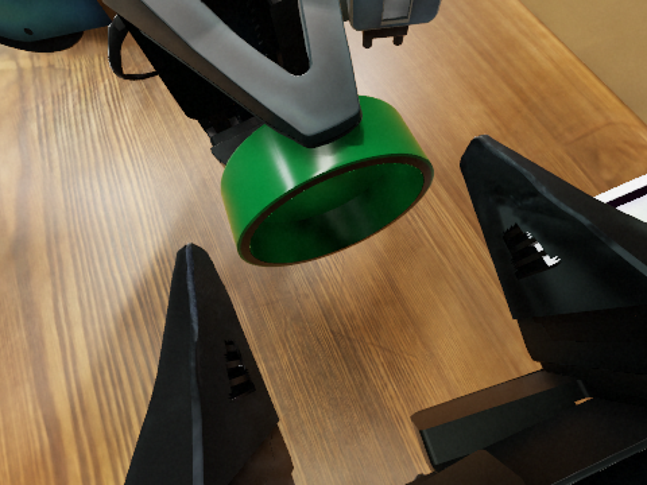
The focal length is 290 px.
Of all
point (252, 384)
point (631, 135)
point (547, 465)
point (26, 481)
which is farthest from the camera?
point (631, 135)

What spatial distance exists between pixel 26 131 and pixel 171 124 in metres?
0.171

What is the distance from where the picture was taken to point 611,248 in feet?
0.195

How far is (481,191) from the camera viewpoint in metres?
0.096

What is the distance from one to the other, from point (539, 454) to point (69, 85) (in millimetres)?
535

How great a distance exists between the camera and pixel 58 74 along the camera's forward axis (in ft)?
1.259

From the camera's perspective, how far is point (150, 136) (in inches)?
13.56

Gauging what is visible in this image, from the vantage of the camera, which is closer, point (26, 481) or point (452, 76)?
point (26, 481)

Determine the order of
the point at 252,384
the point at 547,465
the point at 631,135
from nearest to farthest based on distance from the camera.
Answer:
the point at 547,465 < the point at 252,384 < the point at 631,135

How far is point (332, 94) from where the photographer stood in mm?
65

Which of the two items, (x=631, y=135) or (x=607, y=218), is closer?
(x=607, y=218)

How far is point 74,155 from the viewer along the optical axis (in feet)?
1.132

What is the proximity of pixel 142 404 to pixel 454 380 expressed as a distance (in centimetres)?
27.0

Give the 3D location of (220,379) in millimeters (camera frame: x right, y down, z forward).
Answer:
(-24, 33, 72)

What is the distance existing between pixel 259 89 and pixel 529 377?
0.125 m

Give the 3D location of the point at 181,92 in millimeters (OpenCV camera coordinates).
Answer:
(-56, -60, 121)

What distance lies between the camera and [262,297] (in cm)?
27.9

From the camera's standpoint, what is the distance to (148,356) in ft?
0.894

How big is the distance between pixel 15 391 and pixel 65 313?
0.072 meters

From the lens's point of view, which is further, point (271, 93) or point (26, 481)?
point (26, 481)

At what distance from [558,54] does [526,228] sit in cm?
40.2

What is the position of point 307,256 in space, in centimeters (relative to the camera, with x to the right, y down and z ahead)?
(-0.6, 0.6, 12.2)

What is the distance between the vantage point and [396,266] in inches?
10.87
